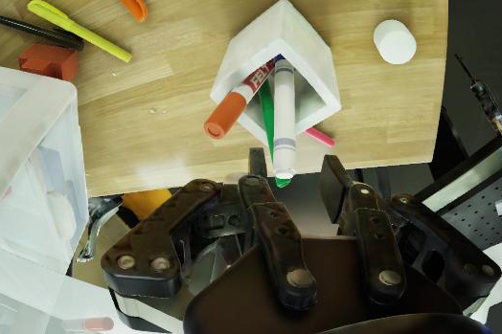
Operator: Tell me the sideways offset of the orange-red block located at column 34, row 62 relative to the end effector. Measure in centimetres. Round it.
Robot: 25 centimeters to the left
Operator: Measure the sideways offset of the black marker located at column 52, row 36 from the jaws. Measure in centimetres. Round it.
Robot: 23 centimeters to the left
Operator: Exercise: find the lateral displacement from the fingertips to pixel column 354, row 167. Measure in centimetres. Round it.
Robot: 11 centimeters to the right
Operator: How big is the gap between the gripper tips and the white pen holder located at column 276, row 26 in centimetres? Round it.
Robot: 10 centimeters
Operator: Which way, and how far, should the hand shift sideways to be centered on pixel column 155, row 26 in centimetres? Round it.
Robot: 11 centimeters to the left
